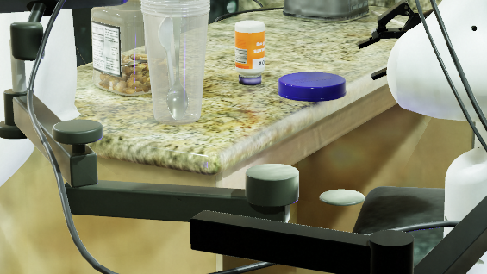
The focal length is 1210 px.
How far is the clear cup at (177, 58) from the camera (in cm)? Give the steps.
Real size ≈ 8.5 cm
Endpoints: (147, 58), (204, 58)
Apparent size = 204 − 147 = 57 px
Distance from the camera = focal length × real size ÷ apparent size = 1210 × 8.5 ÷ 57 = 180.4 cm
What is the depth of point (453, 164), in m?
1.433
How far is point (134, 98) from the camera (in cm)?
196.7
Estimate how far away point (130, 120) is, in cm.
183.9
